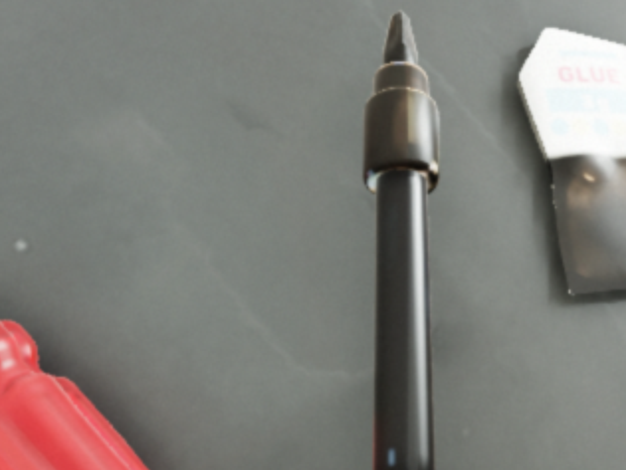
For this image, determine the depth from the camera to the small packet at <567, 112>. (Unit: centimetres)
20.3 cm, roughly.
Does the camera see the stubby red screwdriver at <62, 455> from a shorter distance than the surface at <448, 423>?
Yes
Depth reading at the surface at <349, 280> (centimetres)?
Looks like 18.3 cm.
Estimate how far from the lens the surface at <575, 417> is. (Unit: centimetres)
About 17.3 cm from the camera.
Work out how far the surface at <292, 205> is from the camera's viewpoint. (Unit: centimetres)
Roughly 19.0 cm.
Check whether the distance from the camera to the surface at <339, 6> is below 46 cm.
Yes
